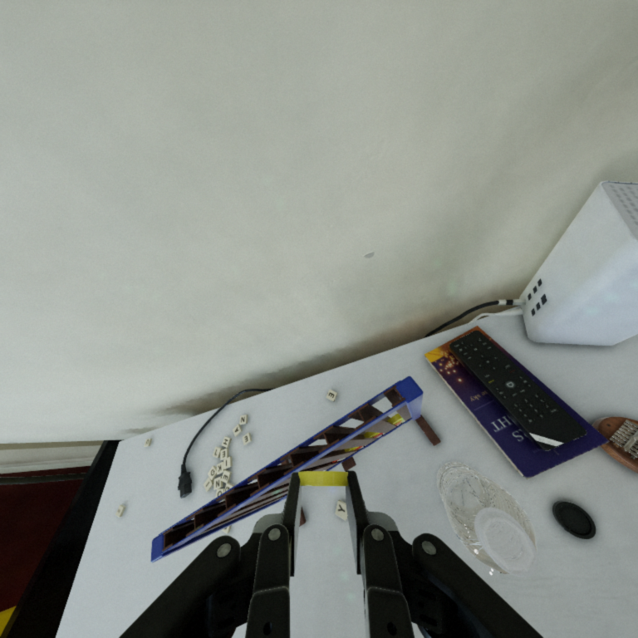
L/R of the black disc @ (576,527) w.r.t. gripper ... right
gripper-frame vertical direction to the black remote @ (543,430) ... down
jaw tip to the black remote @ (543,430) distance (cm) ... 30.1
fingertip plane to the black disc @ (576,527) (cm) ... 11.8
